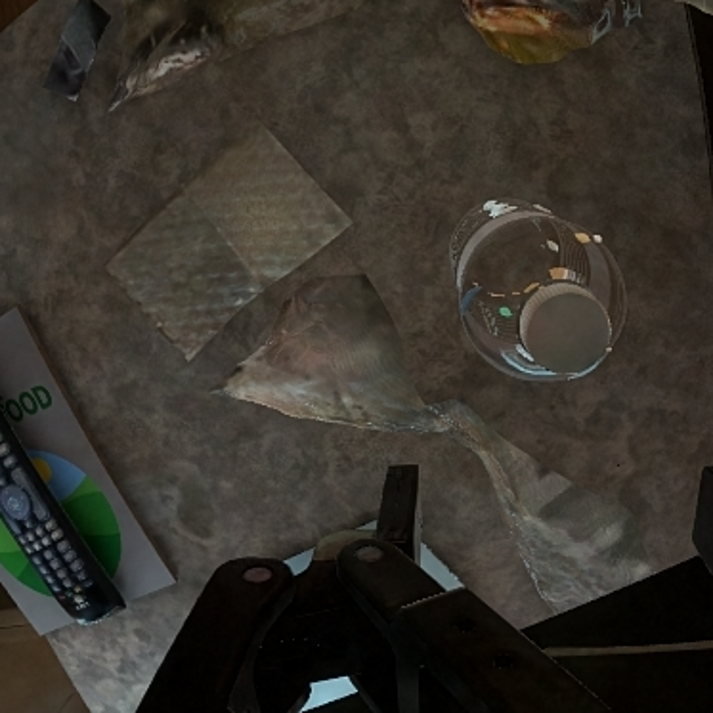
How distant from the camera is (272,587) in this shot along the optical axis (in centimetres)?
10.7

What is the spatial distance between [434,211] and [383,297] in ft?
0.196

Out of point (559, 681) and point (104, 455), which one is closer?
point (559, 681)

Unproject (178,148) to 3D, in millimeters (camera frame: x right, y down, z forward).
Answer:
(-108, -128, 409)

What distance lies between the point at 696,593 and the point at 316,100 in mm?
341

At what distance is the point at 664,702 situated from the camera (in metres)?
0.076

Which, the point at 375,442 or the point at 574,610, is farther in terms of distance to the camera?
the point at 375,442

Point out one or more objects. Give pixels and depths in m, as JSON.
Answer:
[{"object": "flat translucent packet", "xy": [195, 228], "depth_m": 0.410}, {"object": "clear plastic wrap", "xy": [551, 530], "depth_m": 0.428}]

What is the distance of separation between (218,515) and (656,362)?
0.310 metres

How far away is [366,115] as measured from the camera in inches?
15.55

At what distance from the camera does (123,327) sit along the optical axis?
0.444 meters

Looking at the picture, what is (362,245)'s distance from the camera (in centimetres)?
41.7

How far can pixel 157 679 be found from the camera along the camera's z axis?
8.6 cm

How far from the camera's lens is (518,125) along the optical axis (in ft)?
1.272

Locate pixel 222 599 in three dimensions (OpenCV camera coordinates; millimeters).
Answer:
(-22, 37, 104)

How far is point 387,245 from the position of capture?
415 mm

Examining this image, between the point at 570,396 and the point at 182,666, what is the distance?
377 millimetres

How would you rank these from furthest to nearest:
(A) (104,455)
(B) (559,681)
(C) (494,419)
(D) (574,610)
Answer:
(A) (104,455), (C) (494,419), (D) (574,610), (B) (559,681)
